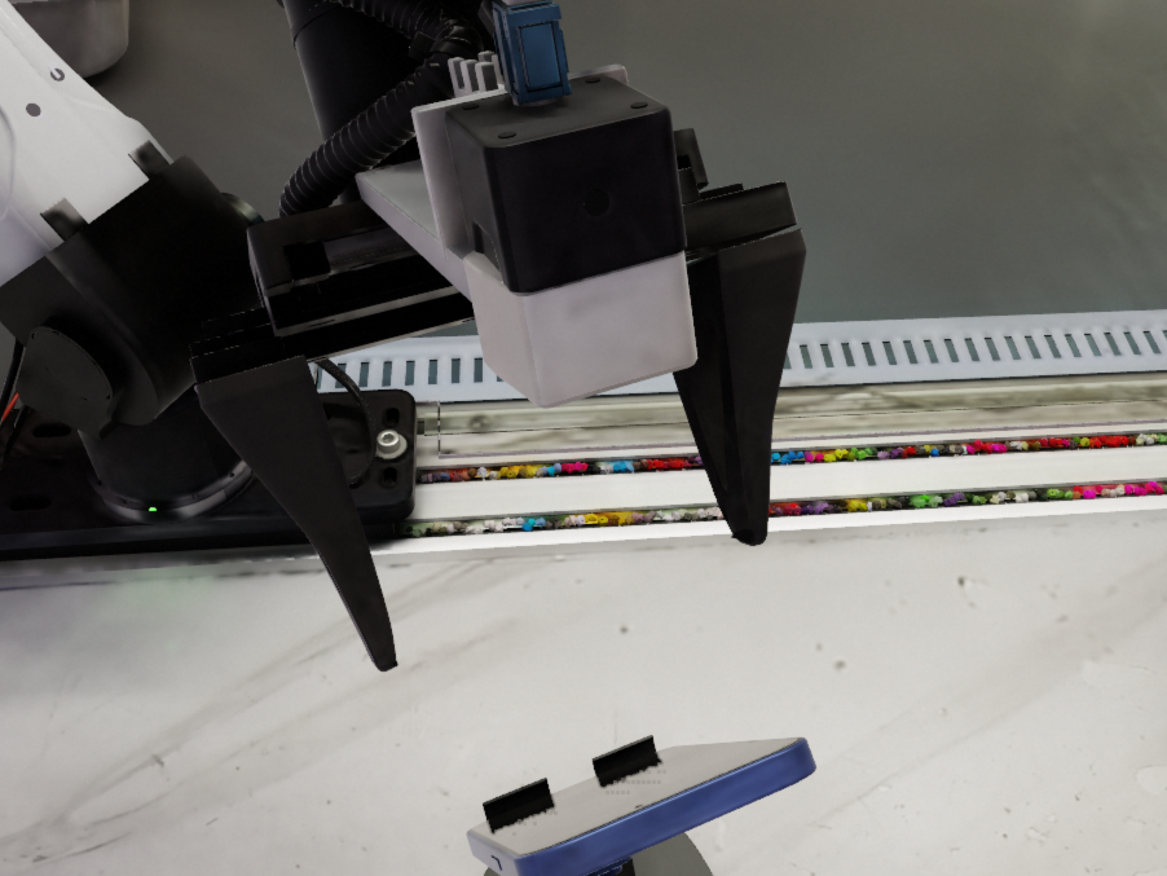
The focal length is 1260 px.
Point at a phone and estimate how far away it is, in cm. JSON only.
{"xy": [704, 774], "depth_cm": 29.1}
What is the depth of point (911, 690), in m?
0.504
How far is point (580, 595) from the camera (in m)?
0.526
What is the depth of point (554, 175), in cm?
19.4
